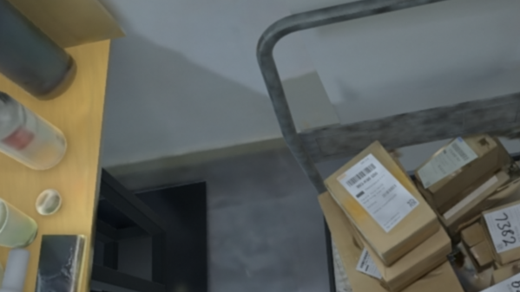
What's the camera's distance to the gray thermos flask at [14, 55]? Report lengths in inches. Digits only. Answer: 43.7
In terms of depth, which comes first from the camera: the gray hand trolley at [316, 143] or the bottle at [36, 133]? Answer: bottle
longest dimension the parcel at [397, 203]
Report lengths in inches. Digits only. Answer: 7.2
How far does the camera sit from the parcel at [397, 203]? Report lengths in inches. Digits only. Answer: 44.6
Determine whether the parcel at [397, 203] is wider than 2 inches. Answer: yep
